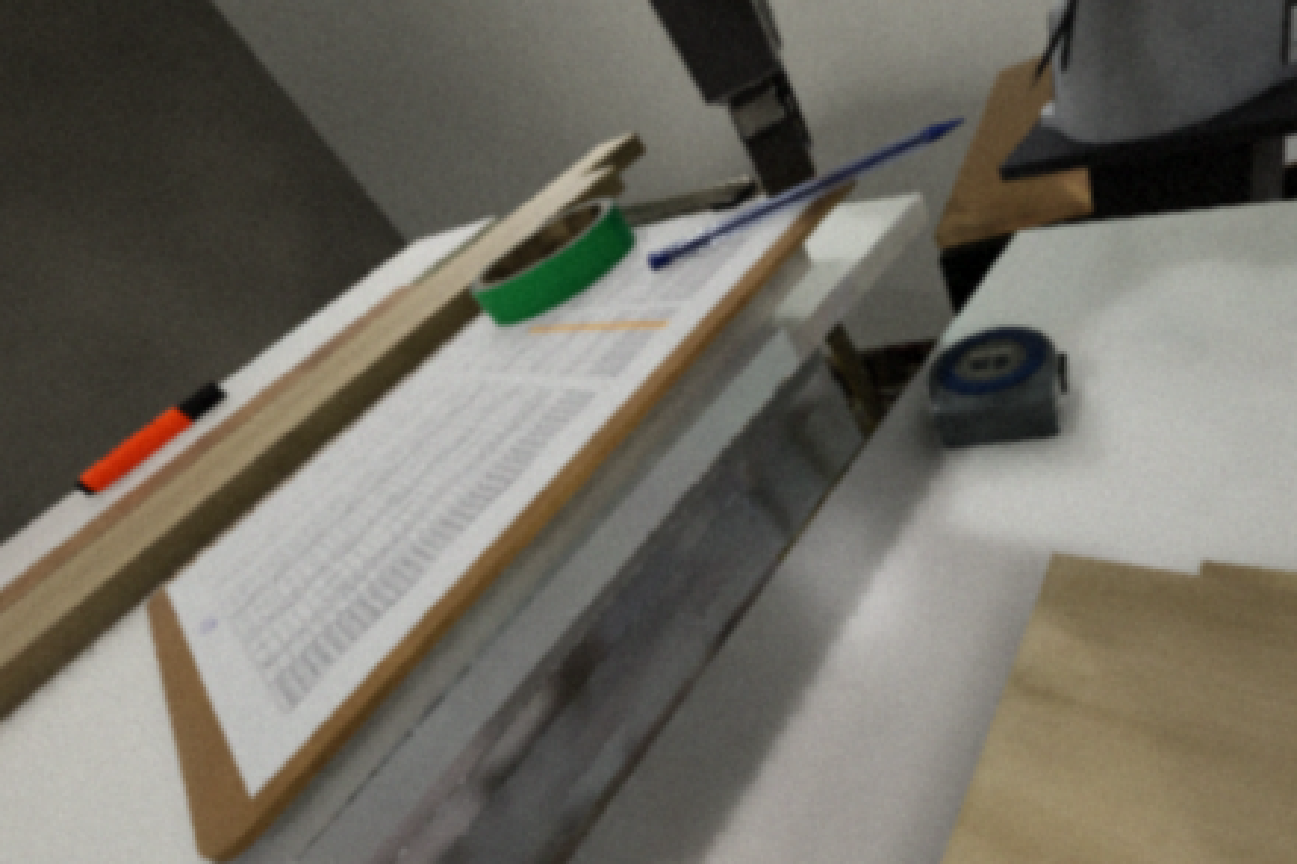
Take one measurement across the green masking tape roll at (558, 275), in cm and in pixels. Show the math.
True span: about 9.0 cm
Edges: (486, 309), (624, 216)
Span in the image = sqrt((624 - 486)^2 + (309 - 216)^2) = 166 px
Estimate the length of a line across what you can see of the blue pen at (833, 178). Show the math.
True span: about 14.5 cm
Edges: (648, 264), (963, 119)
Span in the image = sqrt((963 - 648)^2 + (264 - 119)^2) = 347 px
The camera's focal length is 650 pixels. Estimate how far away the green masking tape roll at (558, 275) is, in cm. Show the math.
Distance from the camera = focal length * true span / span in the image = 650 * 9.0 / 166 = 35.2 cm
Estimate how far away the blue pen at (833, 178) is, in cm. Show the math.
Distance from the camera = focal length * true span / span in the image = 650 * 14.5 / 347 = 27.2 cm
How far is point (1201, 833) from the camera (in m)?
0.168
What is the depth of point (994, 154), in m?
0.957
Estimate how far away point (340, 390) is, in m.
0.375
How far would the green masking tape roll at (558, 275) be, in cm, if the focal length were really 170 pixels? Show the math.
Distance from the camera = focal length * true span / span in the image = 170 * 9.0 / 166 = 9.2 cm
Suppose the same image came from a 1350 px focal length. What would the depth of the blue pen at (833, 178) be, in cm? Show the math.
Distance from the camera = focal length * true span / span in the image = 1350 * 14.5 / 347 = 56.4 cm
